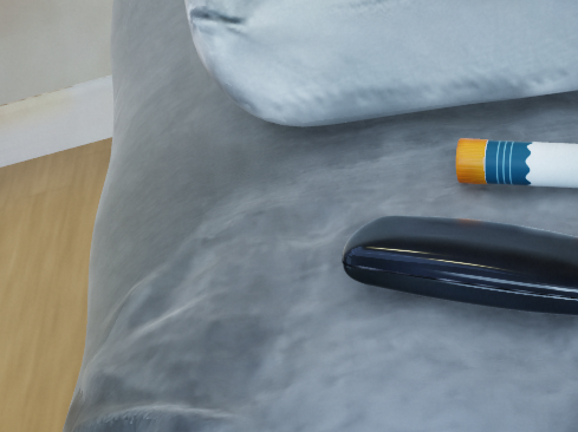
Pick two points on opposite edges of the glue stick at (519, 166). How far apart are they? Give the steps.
Actual span: about 2.6 cm
Endpoints: (519, 185), (521, 141)
Apparent span = sqrt((521 - 519)^2 + (185 - 141)^2) = 44 px
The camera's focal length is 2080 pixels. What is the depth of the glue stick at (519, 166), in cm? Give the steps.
Depth = focal length * actual span / apparent span = 2080 * 2.6 / 44 = 122.9 cm
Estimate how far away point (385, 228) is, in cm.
118.5
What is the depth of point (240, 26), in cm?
130.8
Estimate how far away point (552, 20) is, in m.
1.32
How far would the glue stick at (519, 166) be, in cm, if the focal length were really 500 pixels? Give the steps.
Depth = focal length * actual span / apparent span = 500 * 2.6 / 44 = 29.5 cm
